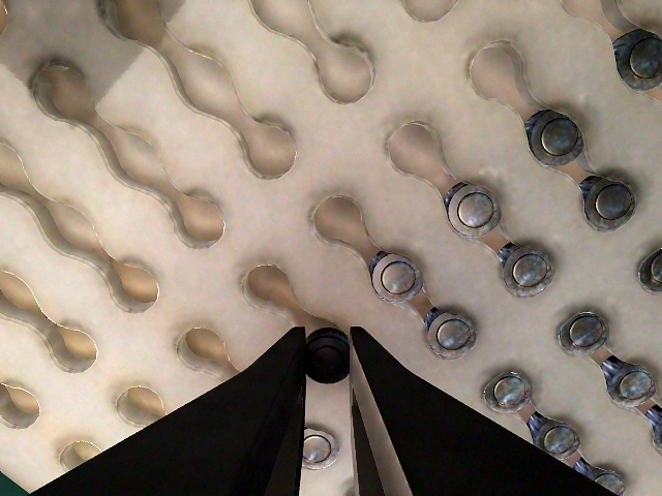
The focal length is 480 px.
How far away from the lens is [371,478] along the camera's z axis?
90 mm

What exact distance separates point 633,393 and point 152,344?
0.380 ft

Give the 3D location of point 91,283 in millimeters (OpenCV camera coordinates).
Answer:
(-55, 8, 109)

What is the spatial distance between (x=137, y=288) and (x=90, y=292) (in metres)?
0.010

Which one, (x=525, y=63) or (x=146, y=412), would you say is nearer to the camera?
(x=525, y=63)

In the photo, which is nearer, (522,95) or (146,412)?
(522,95)

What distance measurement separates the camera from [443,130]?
10.0cm

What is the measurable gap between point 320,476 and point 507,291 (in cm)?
6.6

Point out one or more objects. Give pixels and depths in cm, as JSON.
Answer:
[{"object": "metallic cylinder", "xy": [533, 275], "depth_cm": 10.7}]

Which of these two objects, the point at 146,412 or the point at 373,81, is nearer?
the point at 373,81

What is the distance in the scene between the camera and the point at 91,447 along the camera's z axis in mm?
127

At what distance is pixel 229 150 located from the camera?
101mm

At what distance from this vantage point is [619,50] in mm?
96

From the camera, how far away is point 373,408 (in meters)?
0.066

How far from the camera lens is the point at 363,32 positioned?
0.095m

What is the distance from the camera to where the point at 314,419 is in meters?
0.117

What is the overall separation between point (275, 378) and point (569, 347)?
0.249 feet

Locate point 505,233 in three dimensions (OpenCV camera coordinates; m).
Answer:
(0.039, -0.003, 0.106)
